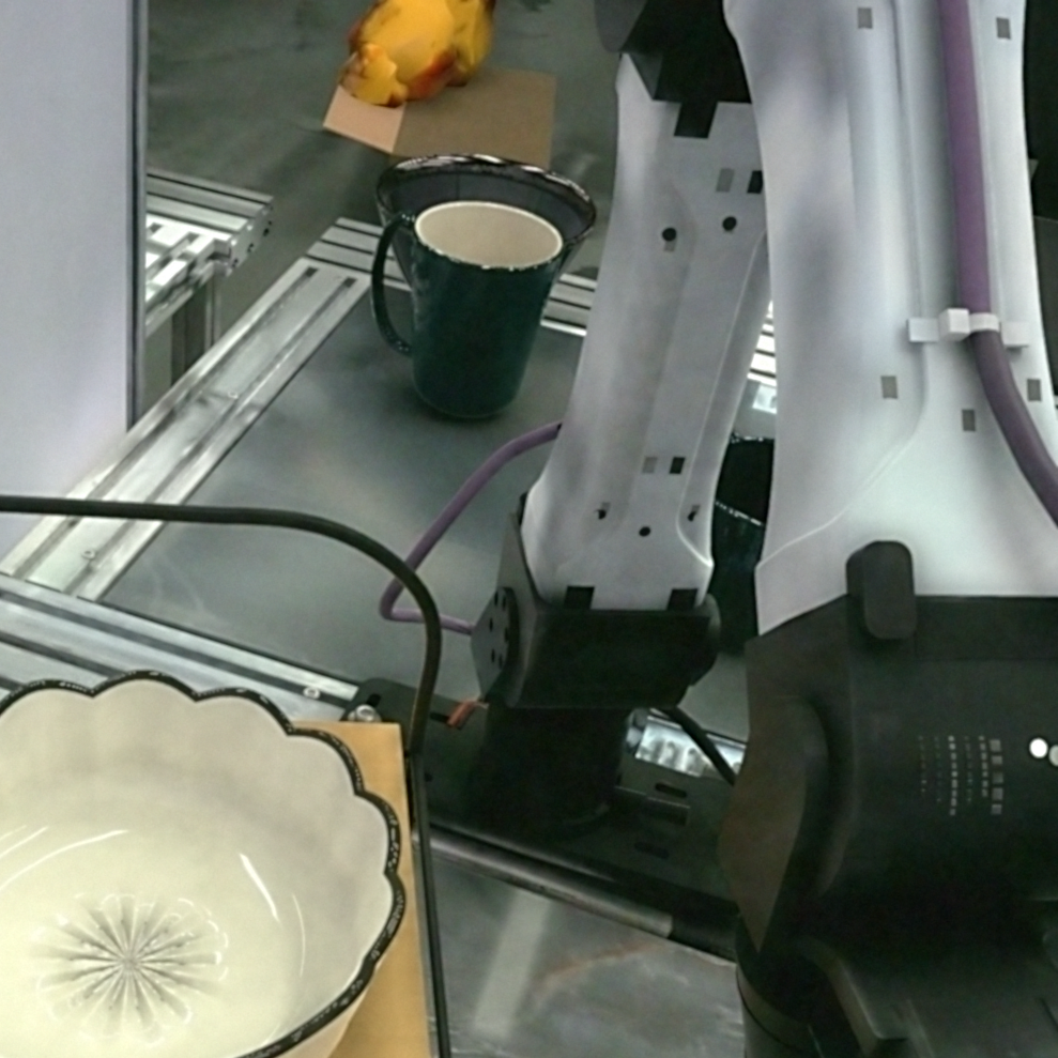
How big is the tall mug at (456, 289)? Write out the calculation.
Actual span ≈ 12.5 cm
Opposite edges: (422, 398), (484, 202)
Apparent span = √((484 − 422)² + (398 − 202)²) = 206 px
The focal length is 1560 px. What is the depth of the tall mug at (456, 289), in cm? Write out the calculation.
Depth = focal length × actual span ÷ apparent span = 1560 × 12.5 ÷ 206 = 94.7 cm
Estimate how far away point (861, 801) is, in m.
0.32
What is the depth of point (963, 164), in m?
0.34
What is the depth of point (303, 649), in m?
0.79
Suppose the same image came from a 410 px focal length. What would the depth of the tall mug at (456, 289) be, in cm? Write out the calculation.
Depth = focal length × actual span ÷ apparent span = 410 × 12.5 ÷ 206 = 24.9 cm
